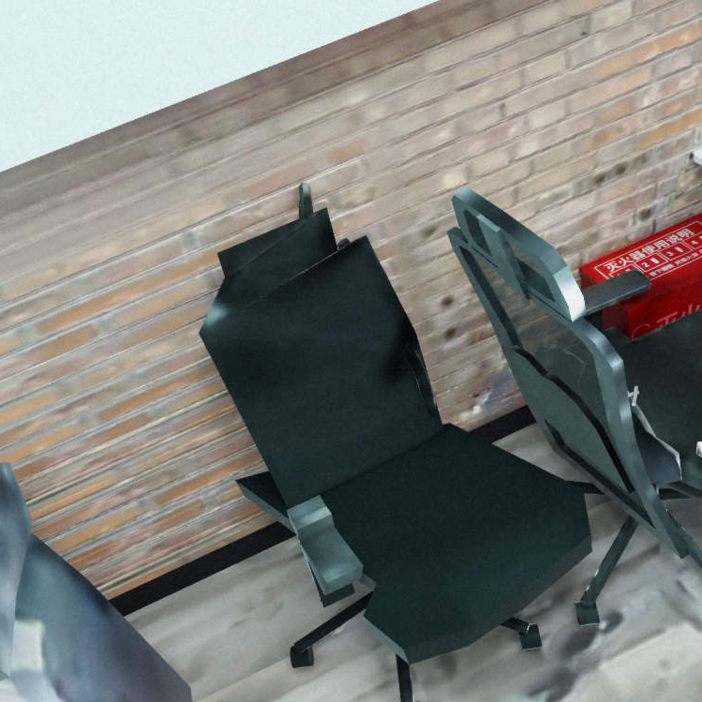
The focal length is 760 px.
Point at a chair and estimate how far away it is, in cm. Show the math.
Position in the image: (304, 308)
Edge pixels: (209, 310), (485, 634)
Size in the image = √((485 - 209)² + (634 - 310)²) = 426 px
Actual size ≈ 93.2 cm
Distance from the camera = focal length · actual size / size in the image = 760 · 93.2 / 426 = 166.3 cm
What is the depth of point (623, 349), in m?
2.048
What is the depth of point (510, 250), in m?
1.400
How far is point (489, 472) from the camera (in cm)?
189.6
